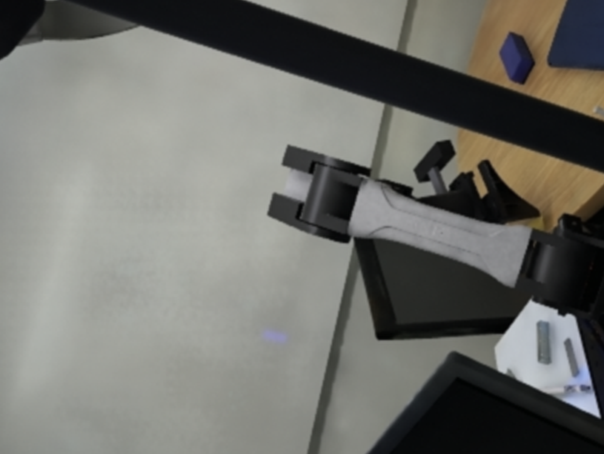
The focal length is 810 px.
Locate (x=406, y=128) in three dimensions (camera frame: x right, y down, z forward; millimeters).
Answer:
(257, -242, 1966)

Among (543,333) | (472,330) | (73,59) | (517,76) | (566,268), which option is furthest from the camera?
(73,59)

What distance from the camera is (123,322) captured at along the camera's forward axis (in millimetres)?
1752

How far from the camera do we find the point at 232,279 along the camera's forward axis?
1809 mm

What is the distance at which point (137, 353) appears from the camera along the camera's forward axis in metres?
1.75

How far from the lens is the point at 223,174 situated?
1.84m

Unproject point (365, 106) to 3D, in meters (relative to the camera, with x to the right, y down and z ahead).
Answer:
(0.151, -0.287, 1.925)

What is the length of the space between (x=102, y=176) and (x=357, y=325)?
660 mm

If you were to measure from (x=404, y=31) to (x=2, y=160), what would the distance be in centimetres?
98.3

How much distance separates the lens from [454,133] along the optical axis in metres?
1.99

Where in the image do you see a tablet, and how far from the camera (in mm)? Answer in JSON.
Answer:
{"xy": [600, 39], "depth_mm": 1197}

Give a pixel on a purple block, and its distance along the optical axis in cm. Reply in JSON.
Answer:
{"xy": [515, 51], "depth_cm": 148.8}

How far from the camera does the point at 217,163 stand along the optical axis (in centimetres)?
183.7

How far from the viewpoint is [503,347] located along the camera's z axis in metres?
1.20

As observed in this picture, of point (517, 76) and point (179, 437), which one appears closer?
point (517, 76)

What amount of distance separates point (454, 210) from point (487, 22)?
763mm

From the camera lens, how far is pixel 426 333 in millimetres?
1232

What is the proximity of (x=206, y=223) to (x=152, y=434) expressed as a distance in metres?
0.46

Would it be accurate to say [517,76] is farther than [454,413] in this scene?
Yes
